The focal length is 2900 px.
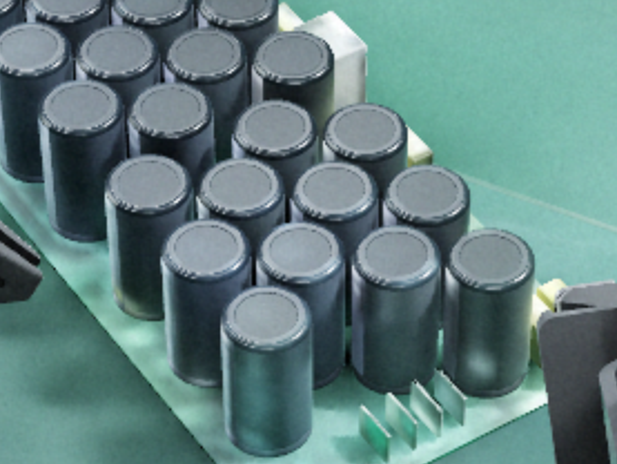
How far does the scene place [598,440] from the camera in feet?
3.00

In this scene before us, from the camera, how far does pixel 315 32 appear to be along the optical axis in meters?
1.26

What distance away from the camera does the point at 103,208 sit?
4.022 ft

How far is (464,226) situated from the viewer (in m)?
1.17

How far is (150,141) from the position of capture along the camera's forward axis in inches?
47.09

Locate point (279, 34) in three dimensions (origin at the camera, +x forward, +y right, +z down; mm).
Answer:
(1237, -12, -84)

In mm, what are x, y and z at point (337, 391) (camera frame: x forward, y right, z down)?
(1178, 12, 65)

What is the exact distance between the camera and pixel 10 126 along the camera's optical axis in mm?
1244

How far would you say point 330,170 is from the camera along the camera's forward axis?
117.7 centimetres

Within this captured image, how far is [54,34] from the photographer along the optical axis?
1238 mm

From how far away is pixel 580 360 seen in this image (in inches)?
35.75

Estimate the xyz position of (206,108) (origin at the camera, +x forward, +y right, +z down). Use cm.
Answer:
(120.4, -4.3, -5.1)
